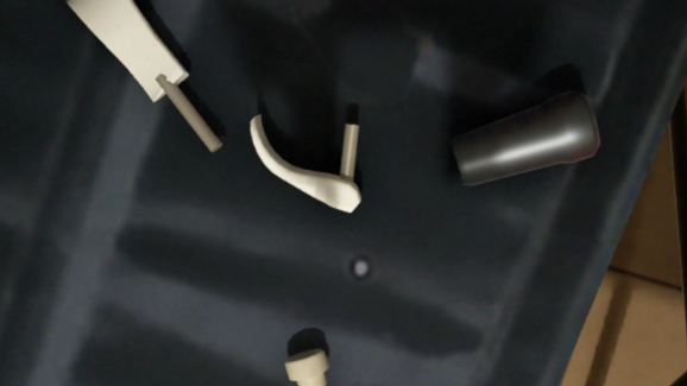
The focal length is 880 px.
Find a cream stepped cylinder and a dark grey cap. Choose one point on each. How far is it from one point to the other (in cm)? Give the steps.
Cream stepped cylinder: pixel (314, 360), depth ≈ 24.9 cm
Dark grey cap: pixel (489, 154), depth ≈ 23.7 cm
Difference in the image plane ≈ 7.4 cm
Depth difference = 24.9 - 23.7 = 1.2 cm
Total distance = √(difference in the image plane² + depth difference²) = √(7.4² + 1.2²) = 7.5 cm
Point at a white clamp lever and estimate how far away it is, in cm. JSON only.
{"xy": [105, 21], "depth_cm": 23.6}
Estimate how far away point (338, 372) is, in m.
0.260
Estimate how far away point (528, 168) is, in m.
0.240
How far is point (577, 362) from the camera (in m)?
0.780
